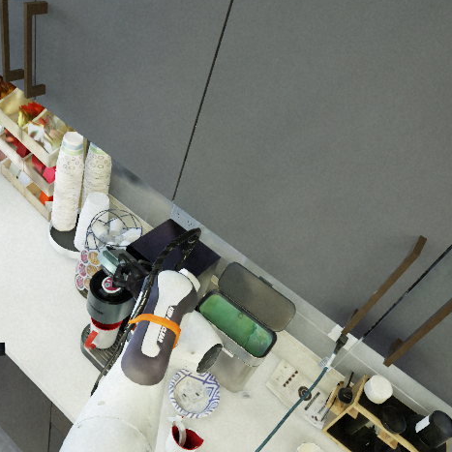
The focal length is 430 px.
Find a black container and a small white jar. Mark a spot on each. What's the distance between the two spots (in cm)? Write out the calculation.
Black container: at (425, 433), depth ≈ 110.2 cm
Small white jar: at (379, 394), depth ≈ 115.0 cm
Difference across the image ≈ 12.6 cm
Depth difference = 115.0 - 110.2 = 4.8 cm
Total distance = √(difference across the image² + depth difference²) = √(12.6² + 4.8²) = 13.5 cm
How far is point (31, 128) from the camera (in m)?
1.441
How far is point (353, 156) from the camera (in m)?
0.650
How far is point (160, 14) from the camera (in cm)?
74.9
